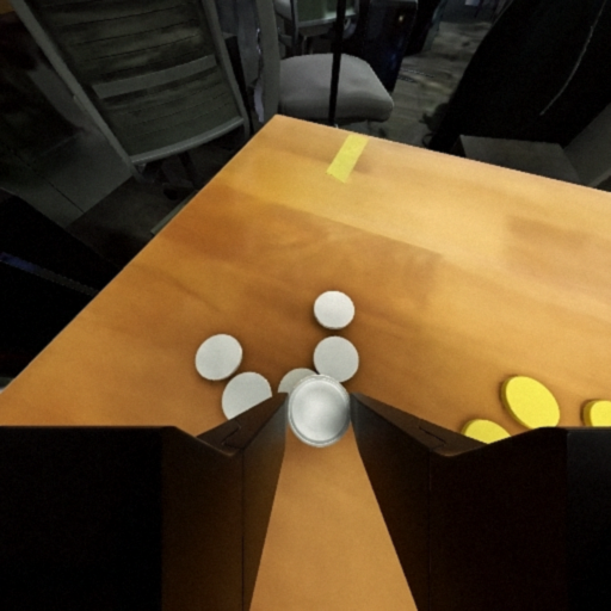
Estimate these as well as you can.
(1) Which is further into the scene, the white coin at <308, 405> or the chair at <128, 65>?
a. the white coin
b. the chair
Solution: b.
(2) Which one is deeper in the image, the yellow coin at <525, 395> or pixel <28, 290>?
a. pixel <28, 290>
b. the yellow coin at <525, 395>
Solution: a.
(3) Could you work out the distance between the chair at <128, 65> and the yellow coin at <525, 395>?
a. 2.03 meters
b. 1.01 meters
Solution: b.
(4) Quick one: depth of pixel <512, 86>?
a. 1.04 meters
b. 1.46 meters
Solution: a.
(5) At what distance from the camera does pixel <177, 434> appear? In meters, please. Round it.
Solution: 0.02 meters
